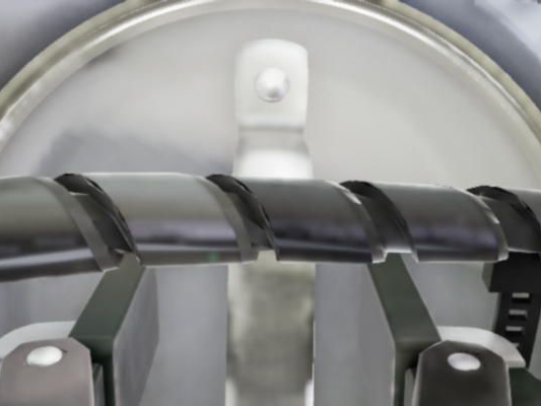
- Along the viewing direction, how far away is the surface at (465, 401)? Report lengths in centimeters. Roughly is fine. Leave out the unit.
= 8
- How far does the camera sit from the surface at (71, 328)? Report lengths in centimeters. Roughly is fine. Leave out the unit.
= 11
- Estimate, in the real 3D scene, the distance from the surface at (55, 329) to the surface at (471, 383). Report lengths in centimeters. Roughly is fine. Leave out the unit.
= 6
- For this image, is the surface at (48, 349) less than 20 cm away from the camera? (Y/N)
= Y
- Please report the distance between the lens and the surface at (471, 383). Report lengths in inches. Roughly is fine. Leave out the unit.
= 3
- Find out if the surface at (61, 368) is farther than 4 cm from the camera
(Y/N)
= Y
